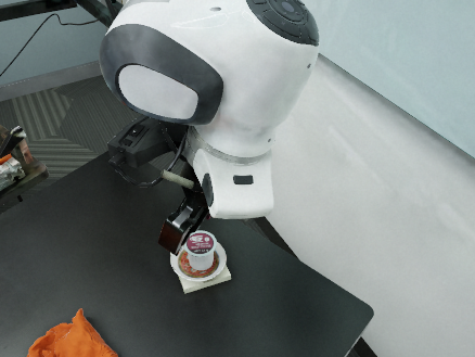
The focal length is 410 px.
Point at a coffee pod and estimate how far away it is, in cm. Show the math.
Position in the image: (203, 249)
Edges: (200, 231), (200, 270)
Size in the image = 270 - 231 = 39 px
Real size ~ 5.9 cm
Depth = focal length * real size / size in the image = 410 * 5.9 / 39 = 62.0 cm
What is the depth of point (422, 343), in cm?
106.4
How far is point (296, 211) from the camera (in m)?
1.435
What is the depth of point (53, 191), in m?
0.801
